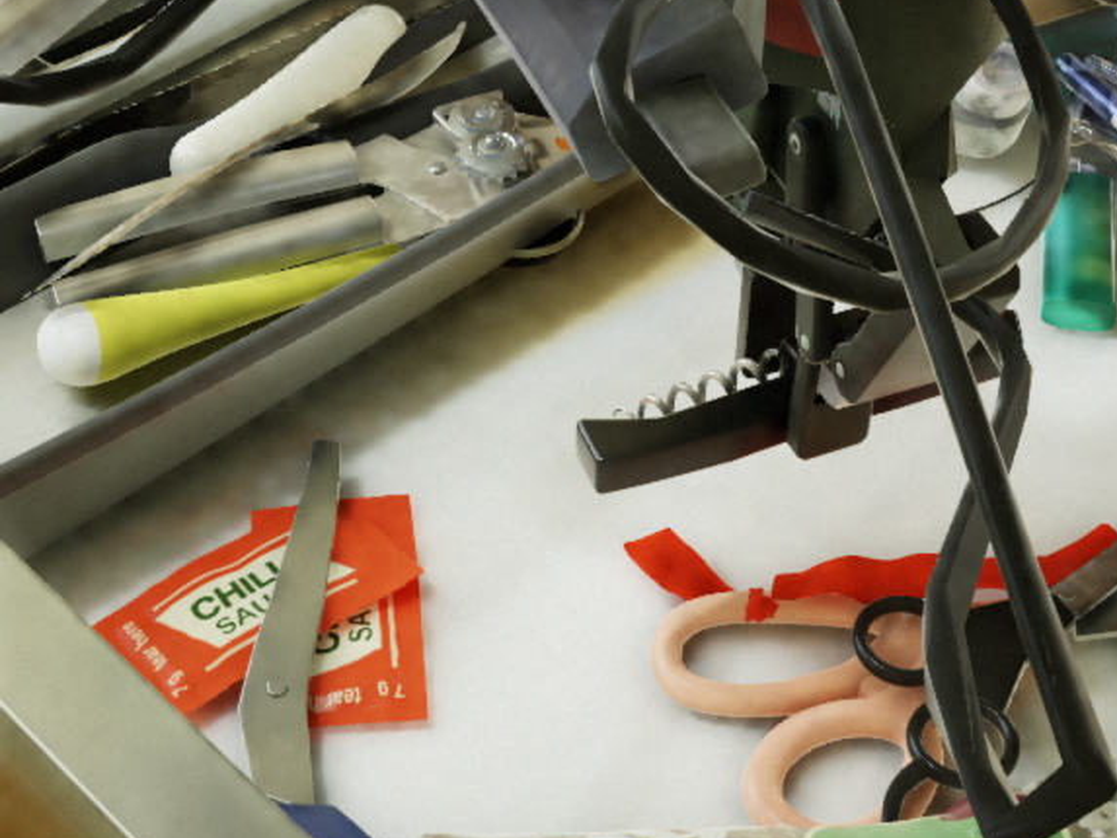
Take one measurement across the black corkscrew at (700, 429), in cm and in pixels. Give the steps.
Physical size ~ 2.4 cm
Endpoints: (681, 382), (715, 466)
Size in pixels = sqrt((715 - 681)**2 + (466 - 382)**2) = 91 px
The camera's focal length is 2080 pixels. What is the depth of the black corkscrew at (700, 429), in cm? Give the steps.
Depth = focal length * physical size / size in pixels = 2080 * 2.4 / 91 = 54.9 cm
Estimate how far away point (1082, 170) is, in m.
0.713
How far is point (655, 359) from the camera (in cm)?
63.9
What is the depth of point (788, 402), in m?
0.546
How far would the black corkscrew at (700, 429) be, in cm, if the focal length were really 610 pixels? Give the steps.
Depth = focal length * physical size / size in pixels = 610 * 2.4 / 91 = 16.1 cm
